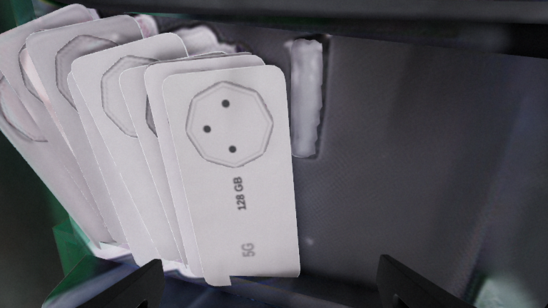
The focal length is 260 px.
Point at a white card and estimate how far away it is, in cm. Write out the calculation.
Pixel: (231, 105)
Edges: (182, 181), (292, 170)
Apparent size = √((292 − 182)² + (181 − 170)²) = 111 px
Actual size ≈ 7.6 cm
Distance from the camera = focal length × actual size / apparent size = 260 × 7.6 / 111 = 17.8 cm
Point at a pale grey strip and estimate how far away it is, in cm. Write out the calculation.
Pixel: (310, 91)
Edges: (306, 156), (307, 39)
Apparent size = √((307 − 306)² + (156 − 39)²) = 117 px
Actual size ≈ 7.1 cm
Distance from the camera = focal length × actual size / apparent size = 260 × 7.1 / 117 = 15.8 cm
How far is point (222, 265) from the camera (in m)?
0.202
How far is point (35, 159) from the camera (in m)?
0.205
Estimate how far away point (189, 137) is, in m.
0.169
